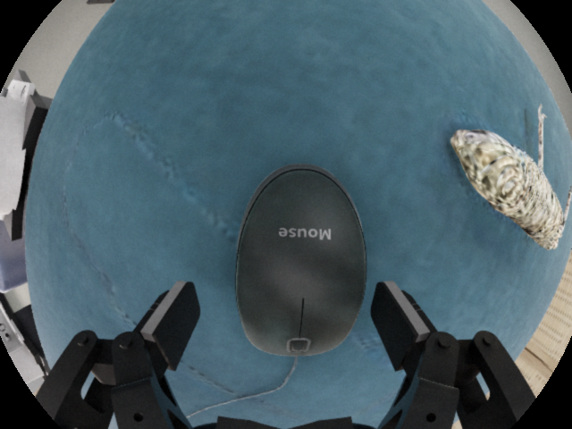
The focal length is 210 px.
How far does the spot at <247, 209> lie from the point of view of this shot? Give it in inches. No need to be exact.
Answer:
4 in
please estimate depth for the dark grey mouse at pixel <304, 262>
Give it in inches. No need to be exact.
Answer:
3 in
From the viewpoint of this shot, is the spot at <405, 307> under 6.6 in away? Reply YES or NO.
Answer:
YES
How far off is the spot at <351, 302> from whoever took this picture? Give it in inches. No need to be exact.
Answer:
3 in
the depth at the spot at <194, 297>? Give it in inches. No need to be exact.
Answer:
4 in
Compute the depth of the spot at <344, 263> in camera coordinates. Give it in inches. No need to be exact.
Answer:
3 in
